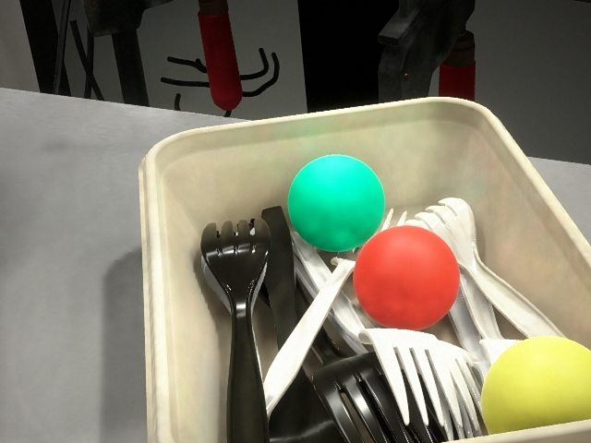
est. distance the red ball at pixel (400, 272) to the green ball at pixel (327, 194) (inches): 2.2
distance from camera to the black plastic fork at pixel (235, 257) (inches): 16.3
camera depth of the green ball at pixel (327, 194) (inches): 16.8
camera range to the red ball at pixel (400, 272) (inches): 15.2
